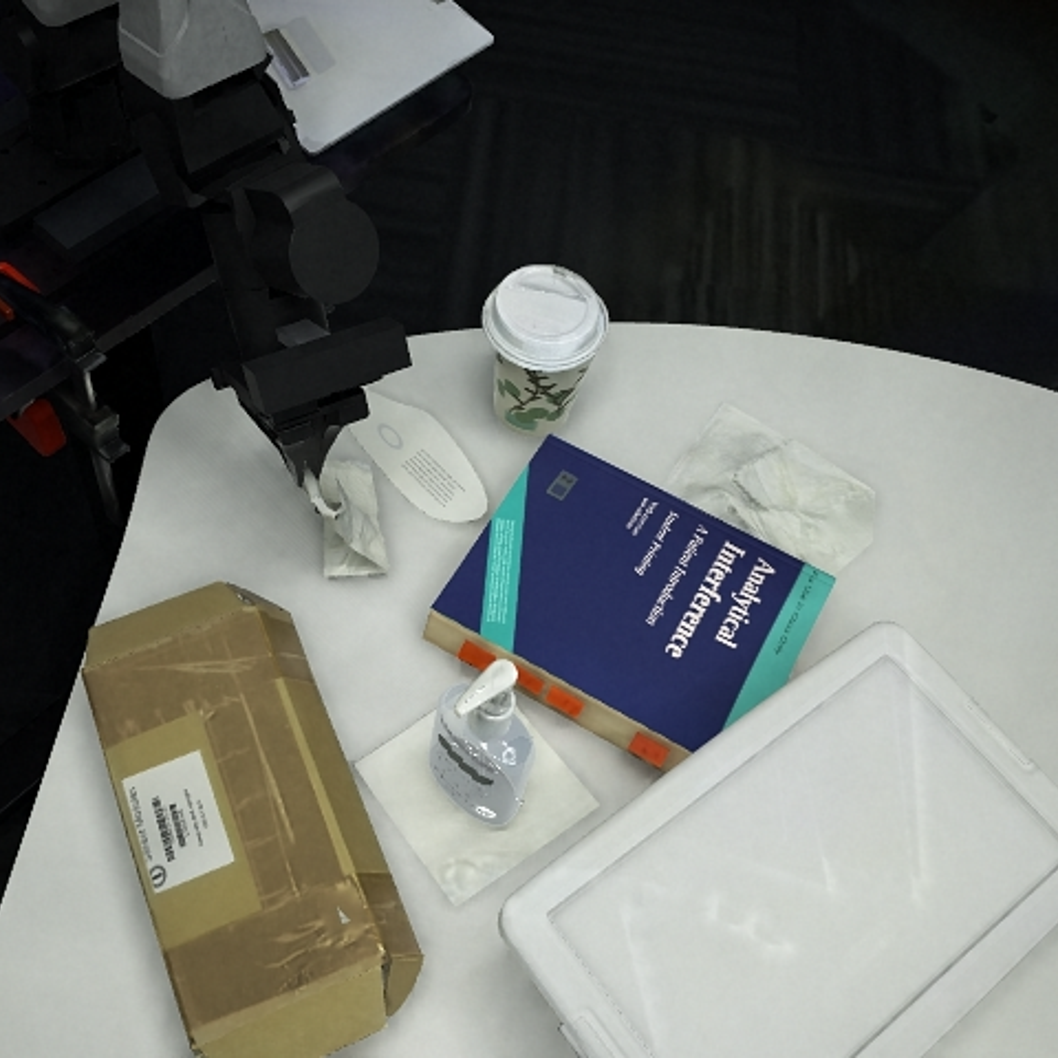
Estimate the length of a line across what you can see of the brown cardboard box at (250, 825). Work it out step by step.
Physical size ≈ 14.2 cm
Edge pixels: (136, 867), (356, 787)
Size in the image = √((356 - 136)² + (867 - 787)²) = 234 px
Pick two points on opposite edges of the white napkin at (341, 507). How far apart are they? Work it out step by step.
Physical size ≈ 9.1 cm
Edge pixels: (333, 461), (354, 575)
Size in the image = √((354 - 333)² + (575 - 461)²) = 116 px
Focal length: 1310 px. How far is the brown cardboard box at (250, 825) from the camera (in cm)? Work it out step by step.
Depth = focal length · physical size / size in the image = 1310 · 14.2 / 234 = 79.5 cm
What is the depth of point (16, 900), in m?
0.818
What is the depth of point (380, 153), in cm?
99.5
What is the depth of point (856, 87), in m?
2.439
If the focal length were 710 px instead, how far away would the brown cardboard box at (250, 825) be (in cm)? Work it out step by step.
Depth = focal length · physical size / size in the image = 710 · 14.2 / 234 = 43.1 cm
